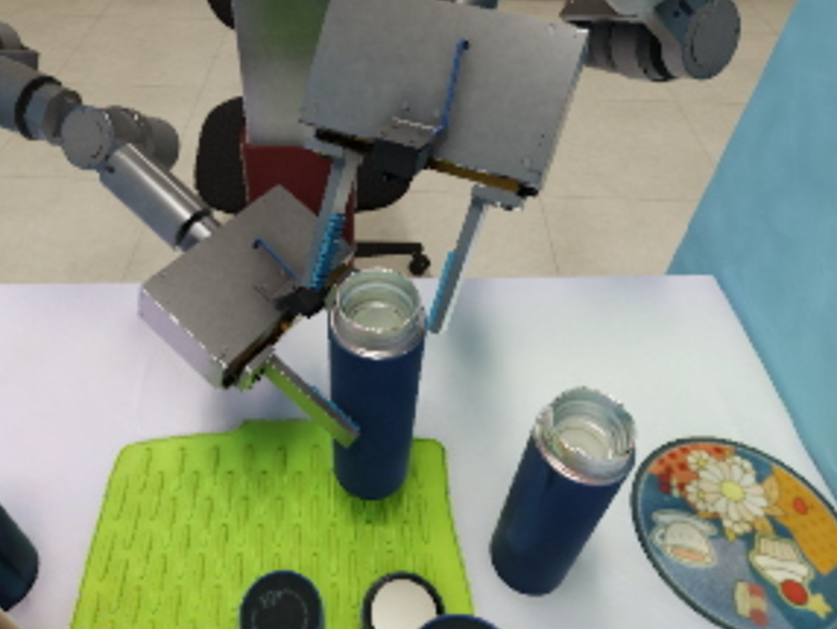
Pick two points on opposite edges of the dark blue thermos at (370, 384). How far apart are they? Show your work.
True span: about 5.7 cm
Edge pixels: (330, 384), (417, 384)
Span in pixels = 417 - 330 = 87 px
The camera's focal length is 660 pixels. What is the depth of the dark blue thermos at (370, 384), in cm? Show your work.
Distance from the camera = focal length * true span / span in pixels = 660 * 5.7 / 87 = 43.2 cm
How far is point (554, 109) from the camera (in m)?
0.339
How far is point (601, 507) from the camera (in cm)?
42.2
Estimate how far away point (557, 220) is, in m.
1.982
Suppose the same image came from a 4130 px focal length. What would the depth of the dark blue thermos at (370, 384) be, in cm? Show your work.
Distance from the camera = focal length * true span / span in pixels = 4130 * 5.7 / 87 = 270.6 cm
